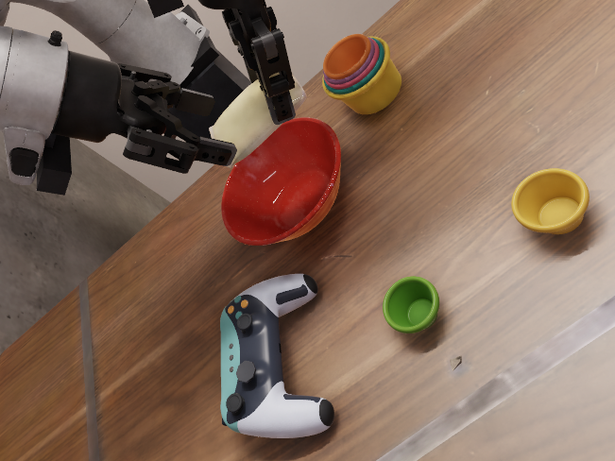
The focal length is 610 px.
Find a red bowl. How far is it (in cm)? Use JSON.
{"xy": [265, 211], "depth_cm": 72.8}
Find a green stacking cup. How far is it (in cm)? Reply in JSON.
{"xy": [411, 295], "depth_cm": 54.0}
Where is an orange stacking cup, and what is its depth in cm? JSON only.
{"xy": [342, 65], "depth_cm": 71.5}
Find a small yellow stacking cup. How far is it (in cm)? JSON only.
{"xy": [553, 199], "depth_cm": 50.6}
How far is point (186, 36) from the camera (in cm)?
104.1
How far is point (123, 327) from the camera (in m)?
0.815
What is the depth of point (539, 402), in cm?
43.6
